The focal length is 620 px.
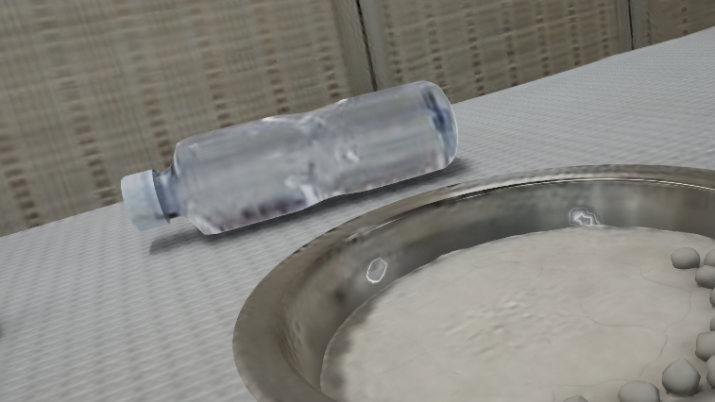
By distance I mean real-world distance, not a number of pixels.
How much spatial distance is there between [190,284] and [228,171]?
6.6 centimetres

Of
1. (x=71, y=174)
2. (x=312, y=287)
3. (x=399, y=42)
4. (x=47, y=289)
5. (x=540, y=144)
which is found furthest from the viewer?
(x=399, y=42)

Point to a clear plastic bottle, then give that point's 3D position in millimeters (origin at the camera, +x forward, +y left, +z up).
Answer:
[395,149], at (338, -21, 28)

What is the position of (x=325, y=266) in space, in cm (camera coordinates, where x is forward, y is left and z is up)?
(17.4, 0.9, -1.8)

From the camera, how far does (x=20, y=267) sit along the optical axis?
0.372 metres

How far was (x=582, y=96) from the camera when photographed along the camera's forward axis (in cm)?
47.9

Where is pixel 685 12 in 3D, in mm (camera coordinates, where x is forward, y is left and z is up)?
(936, -500, 287)

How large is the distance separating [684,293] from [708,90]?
33.3 centimetres

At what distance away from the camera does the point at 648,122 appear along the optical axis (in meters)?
0.370

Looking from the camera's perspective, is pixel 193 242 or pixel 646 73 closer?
pixel 193 242

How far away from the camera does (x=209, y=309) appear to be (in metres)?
0.253

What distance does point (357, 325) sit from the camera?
0.166 m

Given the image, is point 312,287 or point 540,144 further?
point 540,144

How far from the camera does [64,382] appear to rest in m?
0.221

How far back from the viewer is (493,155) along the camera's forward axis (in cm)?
37.6

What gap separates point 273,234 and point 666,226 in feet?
0.660

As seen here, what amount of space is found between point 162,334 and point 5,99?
1.290ft

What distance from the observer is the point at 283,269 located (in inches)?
6.62
